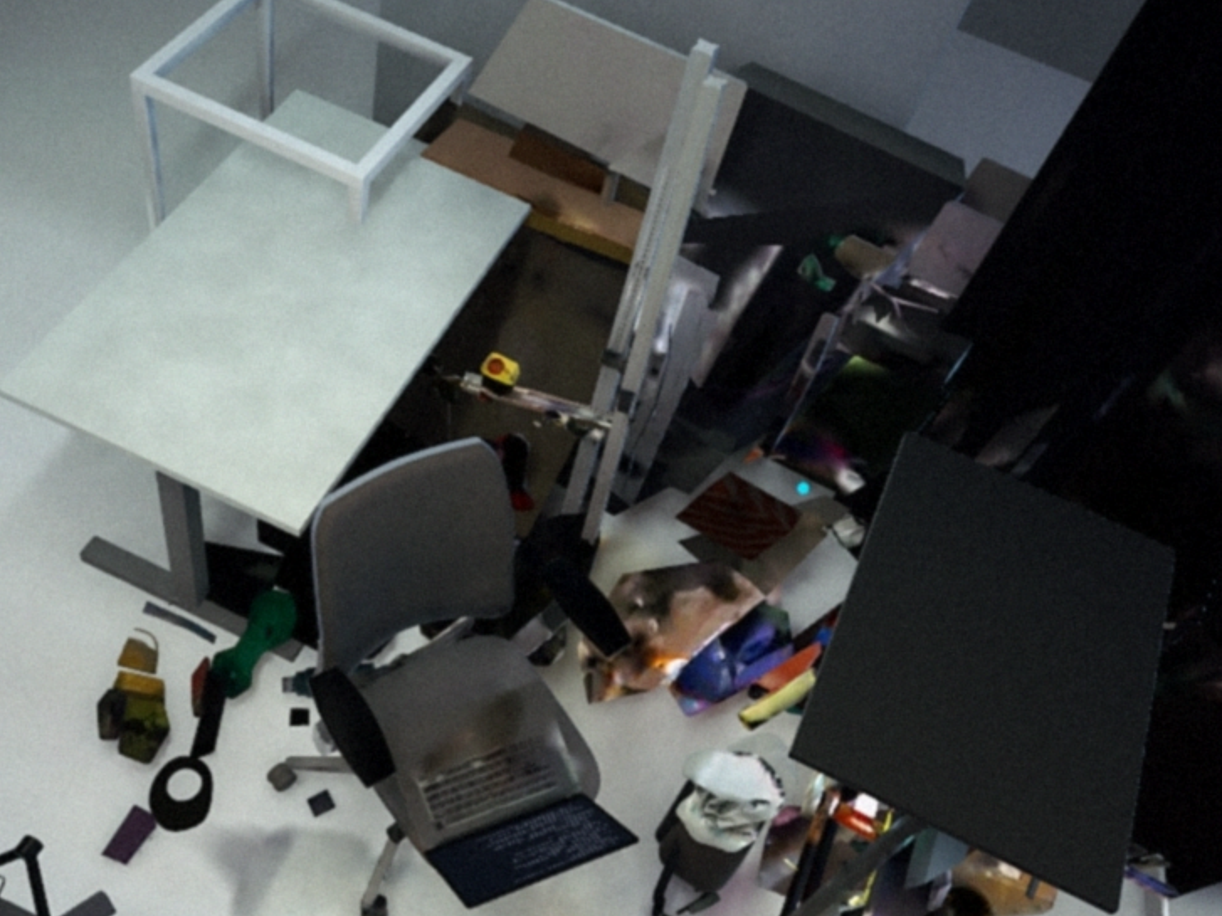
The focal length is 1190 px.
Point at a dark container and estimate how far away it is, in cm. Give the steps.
Location: (711, 868)
Opposite edges: (655, 838), (726, 885)
Span in the image = √((726 − 655)² + (885 − 838)²) = 85 px
Physical span ≈ 20.5 cm
Depth = focal length × physical span / span in the image = 1190 × 20.5 / 85 = 287.0 cm
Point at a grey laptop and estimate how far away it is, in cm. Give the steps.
Location: (476, 814)
Opposite edges: (413, 826), (571, 763)
Span in the image = √((571 − 413)² + (826 − 763)²) = 170 px
Physical span ≈ 34.5 cm
Depth = focal length × physical span / span in the image = 1190 × 34.5 / 170 = 241.5 cm
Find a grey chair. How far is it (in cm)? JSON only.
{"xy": [380, 572], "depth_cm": 235.8}
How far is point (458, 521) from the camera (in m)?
2.376
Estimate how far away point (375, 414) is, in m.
2.718
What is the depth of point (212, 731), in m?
2.971
